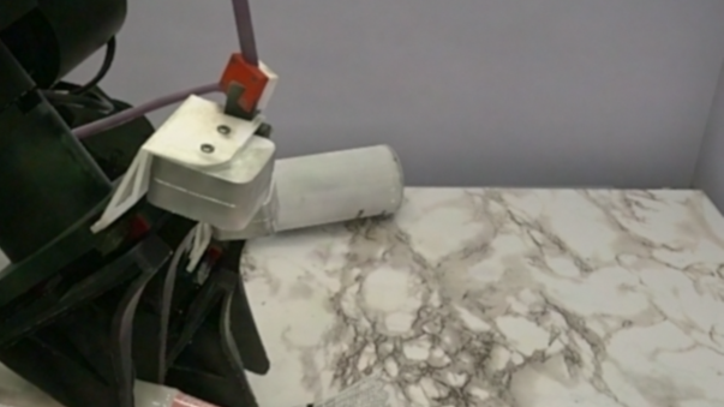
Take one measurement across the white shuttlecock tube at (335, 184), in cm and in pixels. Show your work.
Actual size: about 6.5 cm
Opposite edges: (331, 152), (341, 220)
Size in the image = sqrt((341 - 331)^2 + (220 - 152)^2) = 69 px
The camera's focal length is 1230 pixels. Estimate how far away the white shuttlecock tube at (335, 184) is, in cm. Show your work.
Distance = focal length * actual size / size in the image = 1230 * 6.5 / 69 = 115.9 cm
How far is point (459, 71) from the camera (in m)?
1.240
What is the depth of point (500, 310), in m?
1.062
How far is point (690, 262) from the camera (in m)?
1.147
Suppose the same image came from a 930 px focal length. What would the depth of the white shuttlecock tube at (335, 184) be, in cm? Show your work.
Distance = focal length * actual size / size in the image = 930 * 6.5 / 69 = 87.6 cm
